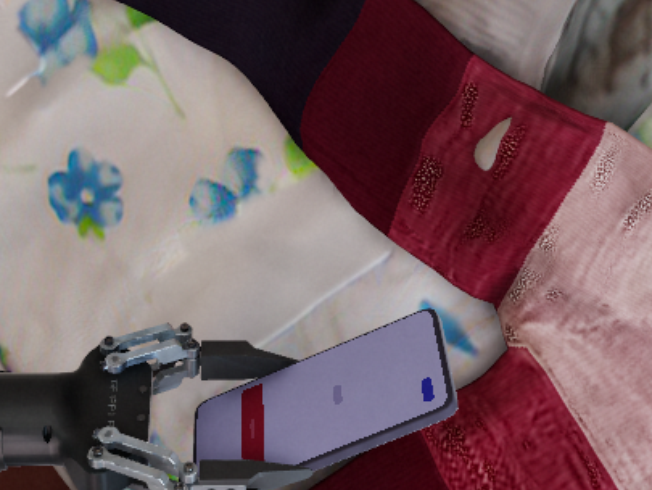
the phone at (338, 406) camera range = 62.6 cm
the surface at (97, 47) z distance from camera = 81.5 cm
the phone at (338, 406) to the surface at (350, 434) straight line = 2.2 cm
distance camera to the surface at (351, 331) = 78.6 cm
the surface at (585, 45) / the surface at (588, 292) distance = 17.0 cm
